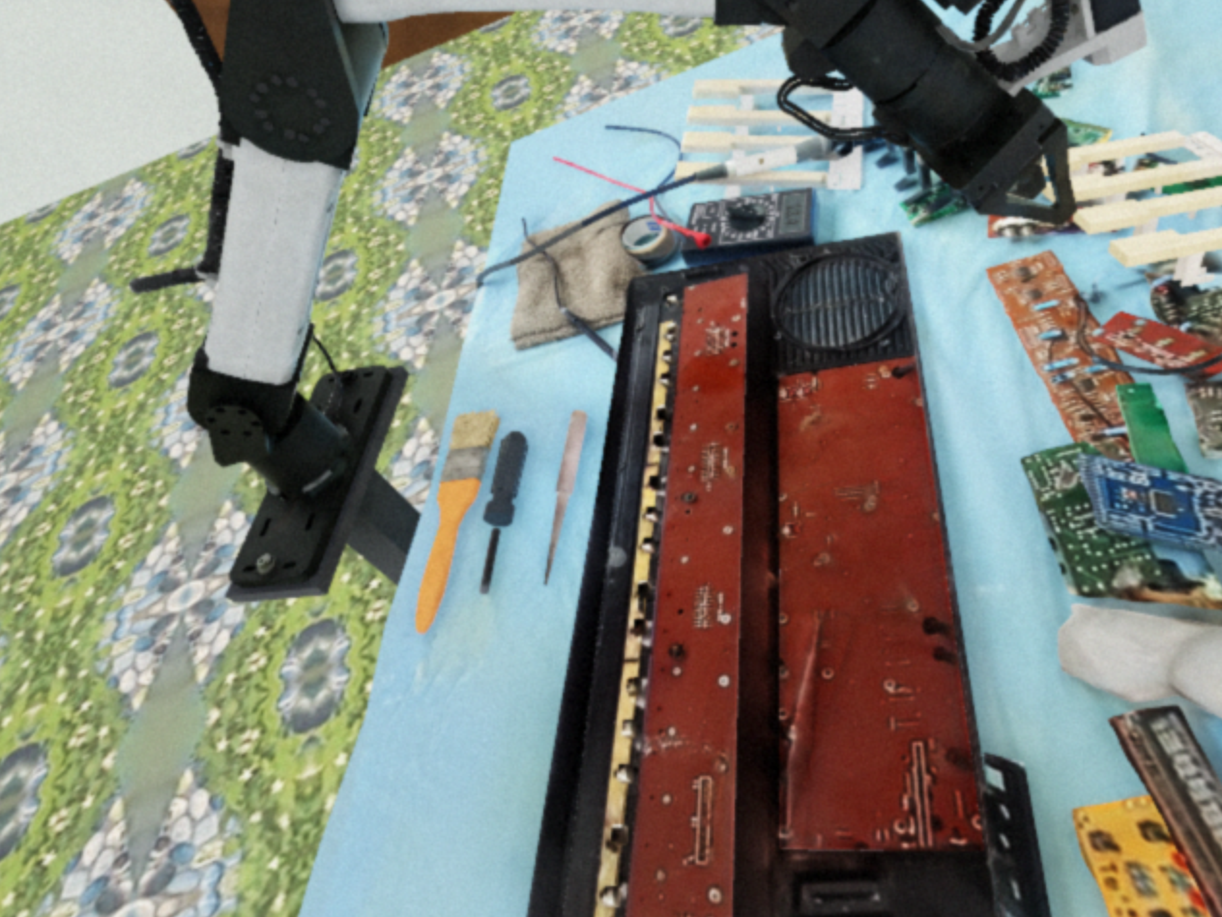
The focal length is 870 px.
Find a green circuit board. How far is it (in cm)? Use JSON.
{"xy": [1085, 571], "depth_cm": 47.4}
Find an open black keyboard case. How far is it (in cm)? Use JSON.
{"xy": [726, 817], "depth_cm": 43.6}
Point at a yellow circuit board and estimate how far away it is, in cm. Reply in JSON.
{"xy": [1139, 861], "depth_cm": 39.7}
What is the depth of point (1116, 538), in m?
0.481
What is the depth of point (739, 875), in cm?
43.9
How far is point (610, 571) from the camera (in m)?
0.558
